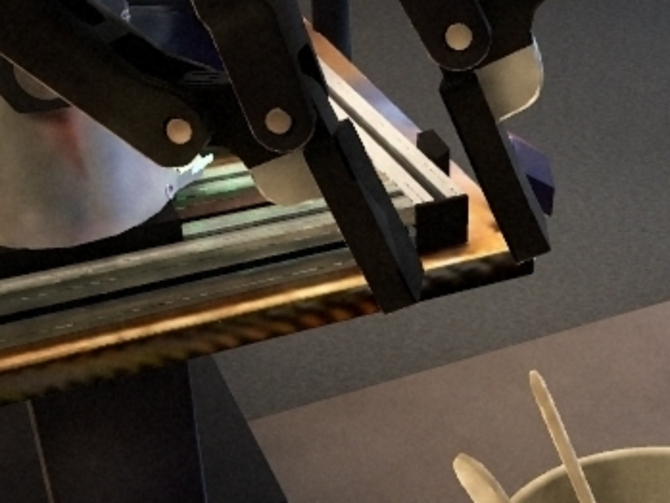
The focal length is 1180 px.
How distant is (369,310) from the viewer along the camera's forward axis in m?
0.80

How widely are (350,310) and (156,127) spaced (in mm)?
580

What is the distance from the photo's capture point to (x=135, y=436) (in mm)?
839

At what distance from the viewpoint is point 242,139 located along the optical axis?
0.741 ft

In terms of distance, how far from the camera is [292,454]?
178.6 centimetres

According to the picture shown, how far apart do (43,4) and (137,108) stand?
0.078 ft

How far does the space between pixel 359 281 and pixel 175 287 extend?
0.12 meters

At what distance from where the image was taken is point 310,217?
0.79m

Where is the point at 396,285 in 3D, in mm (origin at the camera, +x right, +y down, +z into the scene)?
(12, 7, 229)

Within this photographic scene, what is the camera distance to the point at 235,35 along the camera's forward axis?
214mm

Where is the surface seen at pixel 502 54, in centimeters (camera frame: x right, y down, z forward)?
(3.1, -3.6, 21.5)

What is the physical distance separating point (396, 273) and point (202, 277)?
56.1 centimetres

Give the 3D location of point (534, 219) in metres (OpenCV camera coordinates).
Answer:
(0.038, -0.006, 0.222)

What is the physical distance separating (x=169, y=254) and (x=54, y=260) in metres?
0.07

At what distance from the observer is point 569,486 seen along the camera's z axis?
25.8cm

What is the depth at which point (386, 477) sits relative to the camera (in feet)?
5.67

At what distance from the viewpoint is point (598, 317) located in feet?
6.82
